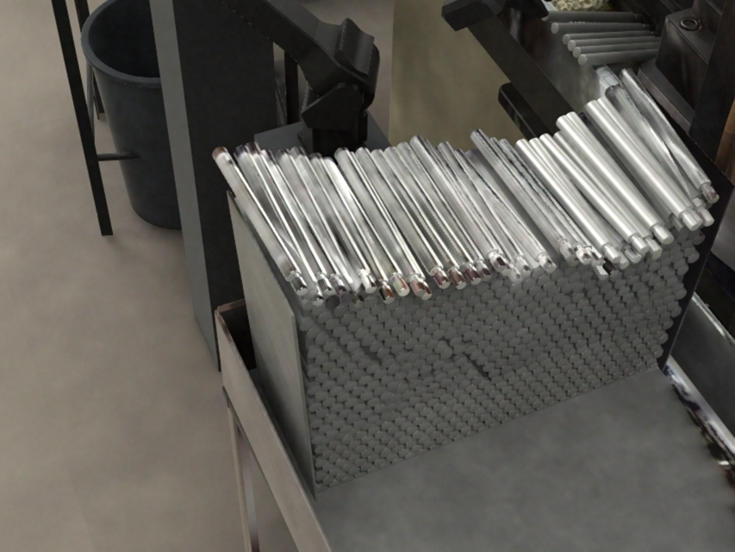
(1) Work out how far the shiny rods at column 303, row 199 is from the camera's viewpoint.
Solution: 1.03 meters.
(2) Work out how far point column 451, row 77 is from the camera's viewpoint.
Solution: 2.03 meters.
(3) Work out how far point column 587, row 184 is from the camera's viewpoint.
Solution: 1.11 meters.
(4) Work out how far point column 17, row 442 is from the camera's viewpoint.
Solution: 2.15 meters.
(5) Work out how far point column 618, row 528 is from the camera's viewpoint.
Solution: 1.14 meters.
